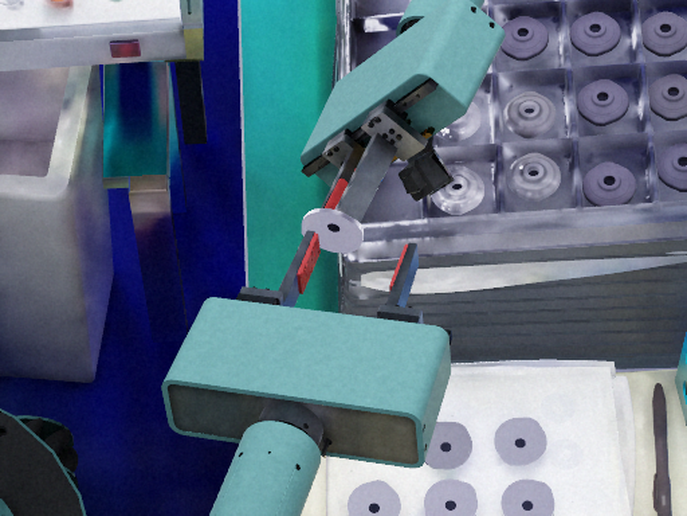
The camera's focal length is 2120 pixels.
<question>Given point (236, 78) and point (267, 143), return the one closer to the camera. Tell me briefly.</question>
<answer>Point (267, 143) is closest.</answer>
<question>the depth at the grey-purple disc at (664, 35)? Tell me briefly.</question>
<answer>Approximately 1.67 m.</answer>
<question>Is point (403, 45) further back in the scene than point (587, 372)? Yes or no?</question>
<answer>no</answer>
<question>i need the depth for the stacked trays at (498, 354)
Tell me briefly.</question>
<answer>Approximately 1.70 m.</answer>
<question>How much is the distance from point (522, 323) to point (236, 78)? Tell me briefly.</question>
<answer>Roughly 1.23 m in a straight line.</answer>
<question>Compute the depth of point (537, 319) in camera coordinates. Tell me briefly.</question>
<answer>1.66 m.</answer>
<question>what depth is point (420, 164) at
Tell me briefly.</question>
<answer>1.40 m, roughly.</answer>
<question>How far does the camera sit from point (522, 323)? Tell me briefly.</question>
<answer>Around 1.66 m.</answer>
